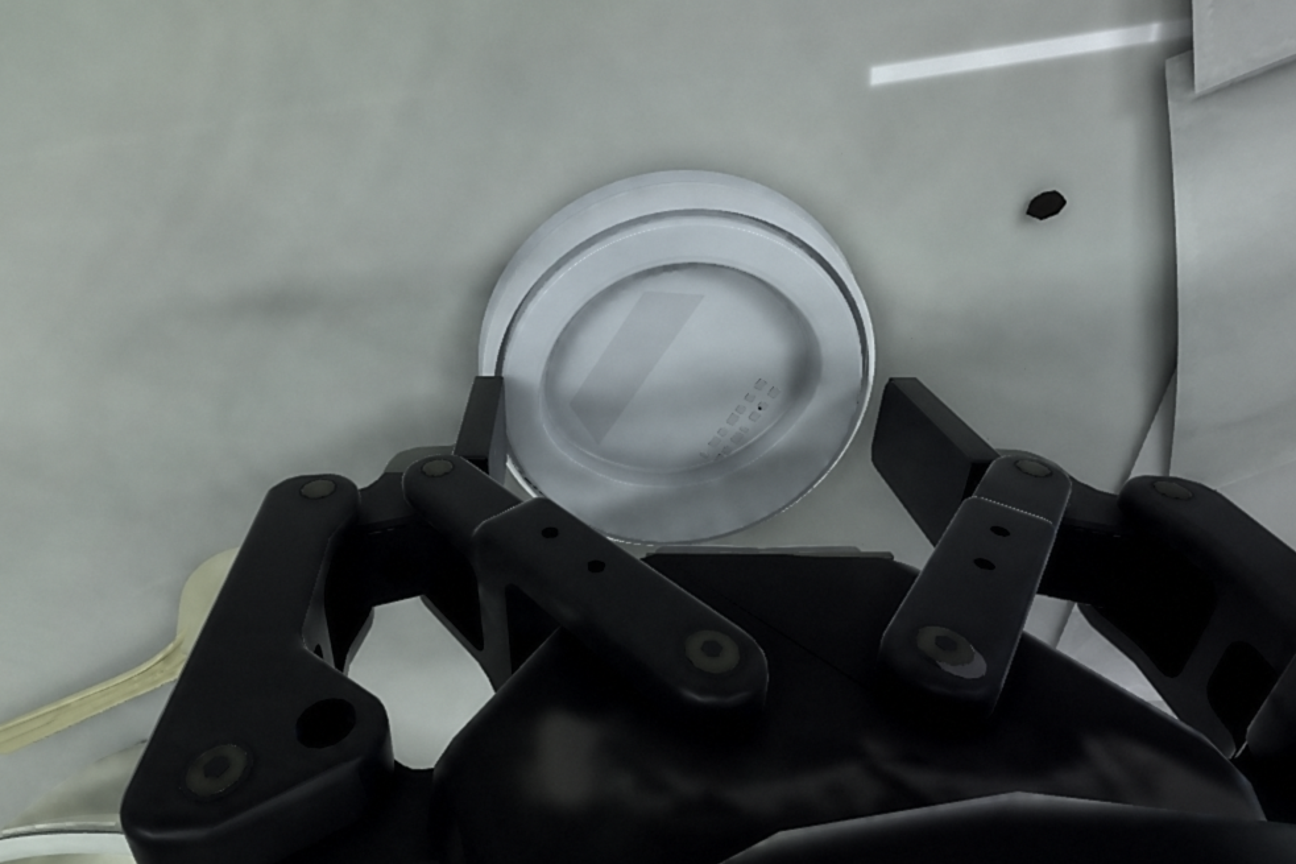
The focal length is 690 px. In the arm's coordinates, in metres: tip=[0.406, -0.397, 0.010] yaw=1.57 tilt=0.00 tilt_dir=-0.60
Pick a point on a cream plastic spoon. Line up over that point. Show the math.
Cream plastic spoon: at (45, 718)
Spot straight below the gripper: (673, 371)
Error right in the image ~ -0.196 m
Error up in the image ~ -0.124 m
Image right, in the arm's axes = (cos(yaw), sin(yaw)) = (cos(1.57), sin(1.57)) = (0.001, 1.000)
Image up, in the arm's axes = (-sin(yaw), cos(yaw)) = (-1.000, 0.001)
Move = error right * image right + error up * image up = -0.196 * (0.001, 1.000) + (-0.124) * (-1.000, 0.001) = (0.124, -0.196) m
Target = tip + move = (0.406, -0.397) + (0.124, -0.196) = (0.530, -0.593) m
Length of the move = sqrt(0.124**2 + (-0.196)**2) = 0.232 m
Already lined up (within 0.02 m)? 0.232 >= 0.02, so no
